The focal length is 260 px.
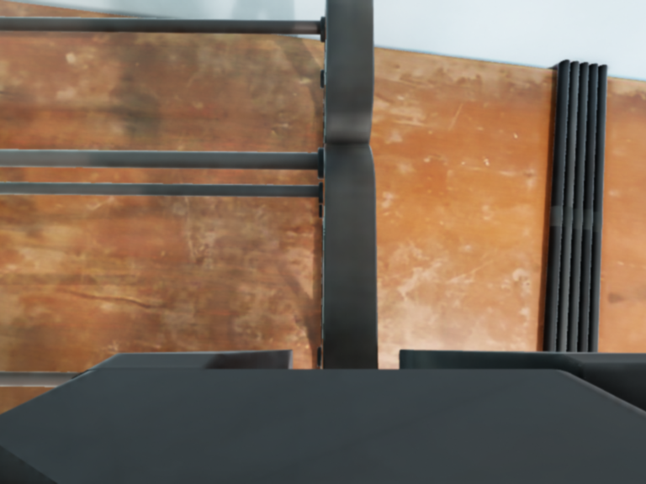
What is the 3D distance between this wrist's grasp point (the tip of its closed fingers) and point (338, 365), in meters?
0.008

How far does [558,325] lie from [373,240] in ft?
1.041

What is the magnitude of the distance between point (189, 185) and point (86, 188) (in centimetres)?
8.3

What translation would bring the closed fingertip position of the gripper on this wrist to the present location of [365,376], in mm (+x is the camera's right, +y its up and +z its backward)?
(-4, 35, 75)

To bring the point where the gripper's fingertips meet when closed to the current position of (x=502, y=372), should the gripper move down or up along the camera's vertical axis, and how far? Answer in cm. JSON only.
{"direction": "up", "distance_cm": 3.5}

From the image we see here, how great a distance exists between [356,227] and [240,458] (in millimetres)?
90

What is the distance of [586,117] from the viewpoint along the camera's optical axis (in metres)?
0.318

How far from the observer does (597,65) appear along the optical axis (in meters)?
0.322

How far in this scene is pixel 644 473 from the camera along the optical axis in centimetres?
1.9

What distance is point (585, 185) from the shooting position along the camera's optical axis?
1.010ft

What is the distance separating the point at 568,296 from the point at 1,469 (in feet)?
1.336

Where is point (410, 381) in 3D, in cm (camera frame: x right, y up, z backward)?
(1.1, -1.8, -3.2)

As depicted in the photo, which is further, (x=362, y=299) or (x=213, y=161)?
(x=213, y=161)

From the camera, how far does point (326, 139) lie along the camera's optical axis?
0.123 meters

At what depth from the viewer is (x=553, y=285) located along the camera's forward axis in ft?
0.959

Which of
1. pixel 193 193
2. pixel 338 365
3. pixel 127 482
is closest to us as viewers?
pixel 127 482

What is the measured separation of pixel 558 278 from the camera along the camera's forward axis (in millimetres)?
293

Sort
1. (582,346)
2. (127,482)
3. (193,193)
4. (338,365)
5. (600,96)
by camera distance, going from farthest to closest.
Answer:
(600,96), (582,346), (193,193), (338,365), (127,482)

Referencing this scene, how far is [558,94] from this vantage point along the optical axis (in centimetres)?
32.2

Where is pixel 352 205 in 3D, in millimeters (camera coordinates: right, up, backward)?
(12, 15, -108)

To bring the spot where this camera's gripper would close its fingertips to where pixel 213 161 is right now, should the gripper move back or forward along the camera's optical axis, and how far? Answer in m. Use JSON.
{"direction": "forward", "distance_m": 0.040}

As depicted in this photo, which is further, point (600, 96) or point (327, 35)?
point (600, 96)

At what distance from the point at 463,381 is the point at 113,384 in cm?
4.3

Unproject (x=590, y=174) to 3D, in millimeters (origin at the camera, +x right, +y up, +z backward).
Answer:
(314, 80, -307)

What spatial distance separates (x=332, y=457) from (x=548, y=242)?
1.261ft

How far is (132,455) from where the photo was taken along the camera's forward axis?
2.4cm
